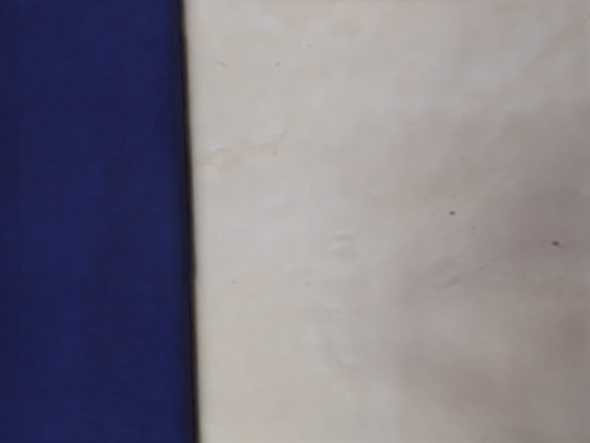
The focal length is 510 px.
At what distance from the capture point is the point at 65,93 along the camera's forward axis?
0.179 m

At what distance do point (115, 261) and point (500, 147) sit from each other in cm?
12.0

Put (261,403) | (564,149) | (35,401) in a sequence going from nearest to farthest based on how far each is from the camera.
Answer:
(564,149), (261,403), (35,401)

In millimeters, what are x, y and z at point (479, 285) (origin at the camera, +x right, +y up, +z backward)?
(46, -16, -127)

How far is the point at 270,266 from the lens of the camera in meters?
0.150

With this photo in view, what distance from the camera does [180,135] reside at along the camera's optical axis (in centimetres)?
15.9

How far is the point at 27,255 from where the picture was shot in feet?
0.595

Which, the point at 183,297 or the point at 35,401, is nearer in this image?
the point at 183,297

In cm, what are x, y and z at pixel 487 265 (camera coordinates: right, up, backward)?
(4.8, -1.1, -12.6)

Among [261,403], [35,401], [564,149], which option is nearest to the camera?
[564,149]

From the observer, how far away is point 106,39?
17.3 cm

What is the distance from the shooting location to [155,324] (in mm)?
158

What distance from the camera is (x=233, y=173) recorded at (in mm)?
156

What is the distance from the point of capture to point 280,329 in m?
0.147

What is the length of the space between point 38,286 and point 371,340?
0.388 ft

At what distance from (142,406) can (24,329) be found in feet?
0.185

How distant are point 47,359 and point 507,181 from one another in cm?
15.6

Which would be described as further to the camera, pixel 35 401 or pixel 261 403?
pixel 35 401

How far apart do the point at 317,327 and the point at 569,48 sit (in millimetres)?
95

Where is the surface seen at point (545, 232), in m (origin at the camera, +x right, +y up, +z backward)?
(0.060, -0.003, -0.122)

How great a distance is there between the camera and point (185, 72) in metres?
0.166

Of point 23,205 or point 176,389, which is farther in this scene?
point 23,205

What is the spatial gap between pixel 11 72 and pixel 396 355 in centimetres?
17.0
